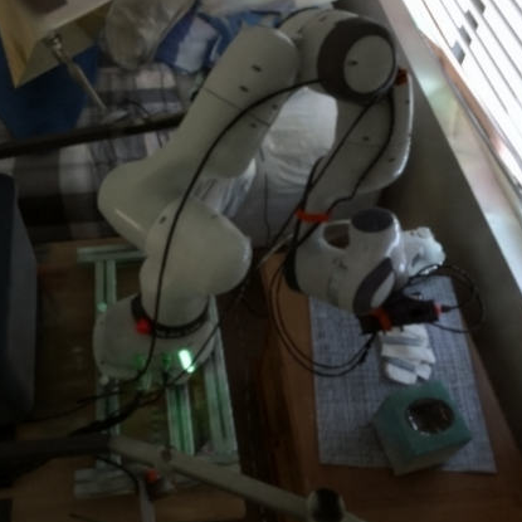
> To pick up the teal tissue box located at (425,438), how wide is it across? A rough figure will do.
16 cm
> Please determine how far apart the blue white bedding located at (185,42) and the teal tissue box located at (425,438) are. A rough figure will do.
127 cm
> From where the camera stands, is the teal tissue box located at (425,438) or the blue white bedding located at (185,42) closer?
the teal tissue box
